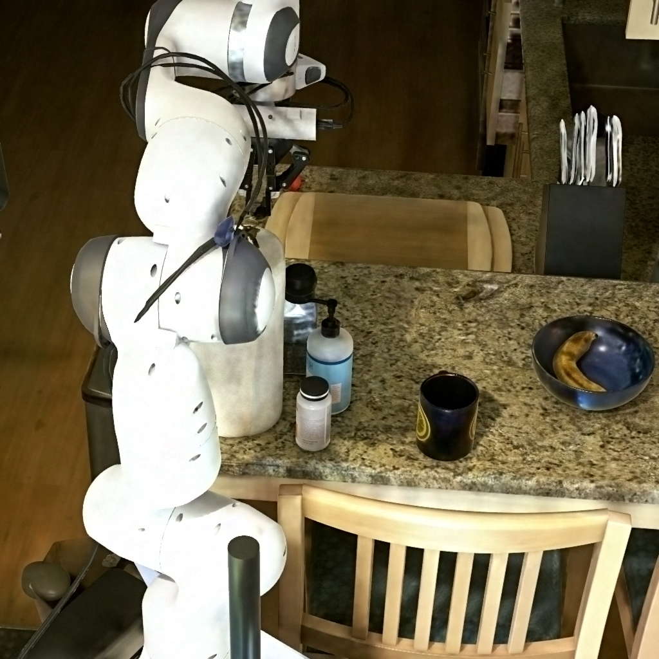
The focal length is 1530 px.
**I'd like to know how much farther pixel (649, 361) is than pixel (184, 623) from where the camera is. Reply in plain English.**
Approximately 0.47 m.

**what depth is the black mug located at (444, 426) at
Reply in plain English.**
Looks like 2.14 m.

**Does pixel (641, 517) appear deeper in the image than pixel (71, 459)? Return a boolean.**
False

